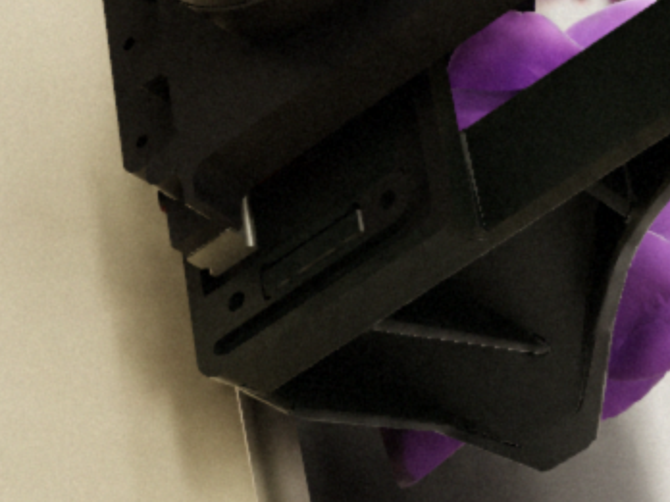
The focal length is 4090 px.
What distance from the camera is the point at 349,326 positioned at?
59.8 centimetres

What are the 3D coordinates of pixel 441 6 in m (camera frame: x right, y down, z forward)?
(0.015, -0.035, 0.579)

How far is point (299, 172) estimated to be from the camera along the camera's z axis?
24.11 inches

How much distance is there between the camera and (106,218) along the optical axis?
661mm

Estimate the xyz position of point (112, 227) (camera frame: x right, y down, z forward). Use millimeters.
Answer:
(-36, -4, 660)

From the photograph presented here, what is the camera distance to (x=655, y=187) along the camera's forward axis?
0.59 m

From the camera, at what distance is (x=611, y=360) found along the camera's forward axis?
65.6 centimetres

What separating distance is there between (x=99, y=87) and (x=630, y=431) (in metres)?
0.12

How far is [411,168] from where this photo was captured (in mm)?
595

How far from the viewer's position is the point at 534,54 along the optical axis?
2.241ft

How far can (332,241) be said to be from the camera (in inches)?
23.52

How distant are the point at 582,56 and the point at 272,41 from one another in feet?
0.15

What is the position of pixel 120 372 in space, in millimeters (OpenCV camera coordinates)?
(-34, 19, 641)

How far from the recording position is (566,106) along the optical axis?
584 millimetres
